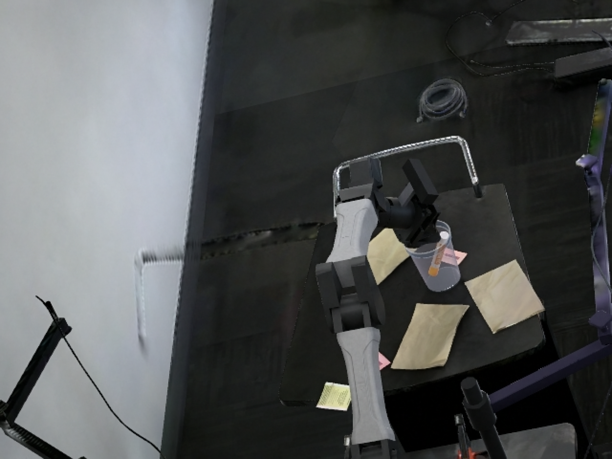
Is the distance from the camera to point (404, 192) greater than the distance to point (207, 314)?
nope
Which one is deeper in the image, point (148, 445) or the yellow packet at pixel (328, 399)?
point (148, 445)
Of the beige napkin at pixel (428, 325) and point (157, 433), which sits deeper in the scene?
point (157, 433)
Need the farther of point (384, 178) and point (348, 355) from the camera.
point (384, 178)
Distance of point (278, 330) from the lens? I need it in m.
6.2 m
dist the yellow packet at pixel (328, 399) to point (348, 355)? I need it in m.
0.3 m
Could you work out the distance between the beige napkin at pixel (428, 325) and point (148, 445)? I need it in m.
1.4 m
